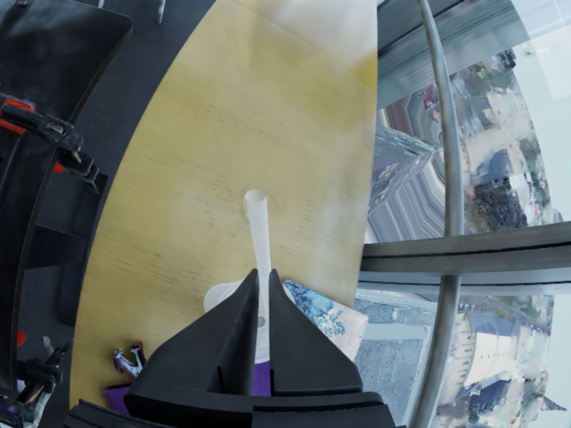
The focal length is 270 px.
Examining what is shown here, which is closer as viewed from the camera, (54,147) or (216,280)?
(54,147)

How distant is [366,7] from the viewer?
29.00 inches

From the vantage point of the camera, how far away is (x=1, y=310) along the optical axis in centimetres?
13.9

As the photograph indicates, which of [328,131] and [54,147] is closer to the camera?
[54,147]

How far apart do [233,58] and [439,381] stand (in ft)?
2.234

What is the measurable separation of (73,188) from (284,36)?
93.2 centimetres

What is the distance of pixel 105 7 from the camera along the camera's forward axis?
0.911 metres

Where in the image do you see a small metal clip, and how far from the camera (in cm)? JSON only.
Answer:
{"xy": [117, 361], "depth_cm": 26.3}

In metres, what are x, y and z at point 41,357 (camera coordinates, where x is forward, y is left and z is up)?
(0.646, 0.956, -0.560)

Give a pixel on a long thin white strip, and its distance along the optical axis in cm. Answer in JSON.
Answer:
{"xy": [261, 228], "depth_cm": 9.6}

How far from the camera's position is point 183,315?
33.9 cm

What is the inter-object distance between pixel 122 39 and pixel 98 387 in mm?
446

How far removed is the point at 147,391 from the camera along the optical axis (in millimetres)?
46

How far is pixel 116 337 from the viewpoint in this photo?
0.935 ft

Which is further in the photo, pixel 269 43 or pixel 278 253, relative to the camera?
pixel 269 43

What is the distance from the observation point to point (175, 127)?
368 millimetres

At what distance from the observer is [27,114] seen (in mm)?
143

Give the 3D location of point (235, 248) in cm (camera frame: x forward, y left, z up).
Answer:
(39.4, 7.4, -5.1)

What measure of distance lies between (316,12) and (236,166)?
52.1 centimetres
